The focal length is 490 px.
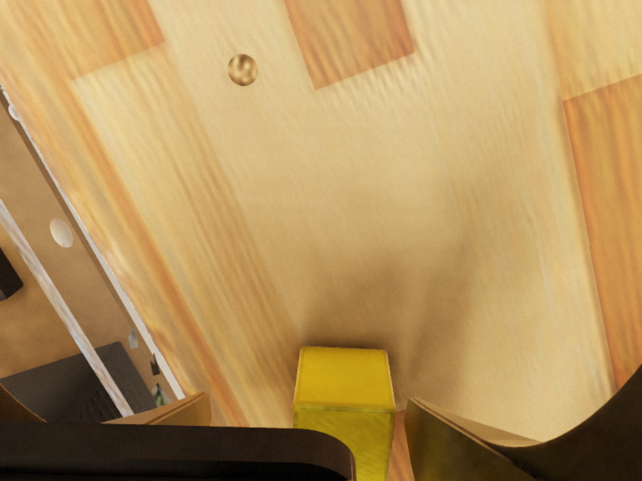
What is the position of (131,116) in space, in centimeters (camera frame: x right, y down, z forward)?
(-5.2, -3.4, 13.7)

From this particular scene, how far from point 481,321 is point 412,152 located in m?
0.06

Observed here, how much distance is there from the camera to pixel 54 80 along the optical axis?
0.439 ft

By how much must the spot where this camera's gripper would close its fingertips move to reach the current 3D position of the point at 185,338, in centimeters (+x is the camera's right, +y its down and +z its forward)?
(-4.1, -2.0, 0.5)

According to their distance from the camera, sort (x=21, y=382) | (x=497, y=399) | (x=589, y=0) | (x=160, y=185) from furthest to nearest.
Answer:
(x=21, y=382) → (x=497, y=399) → (x=160, y=185) → (x=589, y=0)

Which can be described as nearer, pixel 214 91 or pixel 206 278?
pixel 214 91

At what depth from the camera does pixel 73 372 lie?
21.82 inches

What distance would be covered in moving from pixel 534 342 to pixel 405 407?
4.8 centimetres

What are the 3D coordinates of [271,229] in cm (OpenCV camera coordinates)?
(-1.5, -0.3, 14.7)

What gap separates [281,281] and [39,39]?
0.09 m

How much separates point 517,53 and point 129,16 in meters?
0.10

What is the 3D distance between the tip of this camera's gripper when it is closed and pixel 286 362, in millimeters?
16

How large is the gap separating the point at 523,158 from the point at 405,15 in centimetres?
5.0

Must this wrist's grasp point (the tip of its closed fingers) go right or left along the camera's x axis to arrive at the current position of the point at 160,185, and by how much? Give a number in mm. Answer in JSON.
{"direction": "left", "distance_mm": 43}

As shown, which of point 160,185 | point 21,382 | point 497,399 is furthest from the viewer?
point 21,382

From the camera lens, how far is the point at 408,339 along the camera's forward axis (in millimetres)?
160

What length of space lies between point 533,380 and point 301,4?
0.446 feet

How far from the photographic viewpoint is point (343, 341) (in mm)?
161

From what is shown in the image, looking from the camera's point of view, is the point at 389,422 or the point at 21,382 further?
the point at 21,382

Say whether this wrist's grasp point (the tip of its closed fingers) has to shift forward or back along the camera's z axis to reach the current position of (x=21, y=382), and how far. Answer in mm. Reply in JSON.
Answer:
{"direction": "forward", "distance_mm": 427}

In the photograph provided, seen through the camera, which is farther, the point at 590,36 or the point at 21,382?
the point at 21,382

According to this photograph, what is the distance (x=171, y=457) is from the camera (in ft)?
0.12

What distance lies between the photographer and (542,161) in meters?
0.14

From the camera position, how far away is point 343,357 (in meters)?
0.15

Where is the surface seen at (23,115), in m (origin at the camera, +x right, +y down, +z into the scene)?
(-0.083, -0.035, 0.138)

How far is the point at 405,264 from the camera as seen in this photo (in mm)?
150

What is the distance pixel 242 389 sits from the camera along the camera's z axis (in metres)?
0.17
